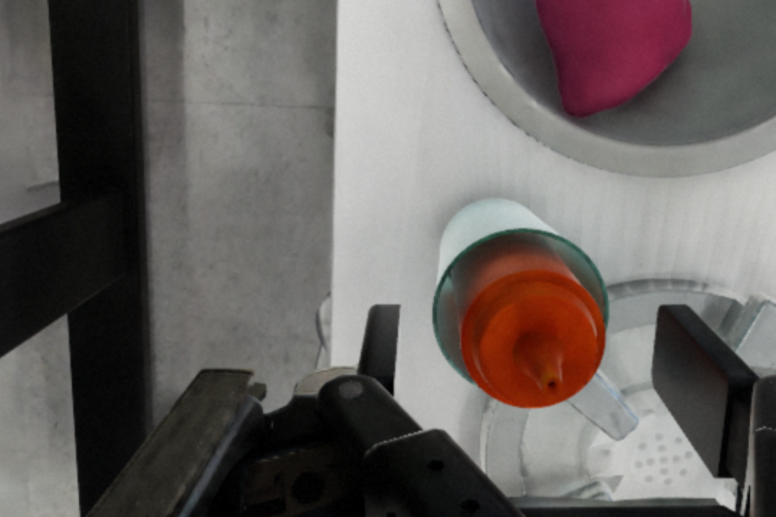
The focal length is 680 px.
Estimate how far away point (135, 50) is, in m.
0.593
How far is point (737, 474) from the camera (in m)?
0.125
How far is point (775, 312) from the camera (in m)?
0.224
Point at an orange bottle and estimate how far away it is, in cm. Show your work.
Location: (516, 355)
Endpoints: (461, 352), (586, 290)
Span in pixels = sqrt((586 - 461)^2 + (352 - 290)^2) = 140 px
Physical span: about 3.3 cm
Depth = focal length * physical span / span in pixels = 680 * 3.3 / 140 = 16.0 cm
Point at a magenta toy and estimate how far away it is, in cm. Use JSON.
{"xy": [601, 12], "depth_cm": 23.7}
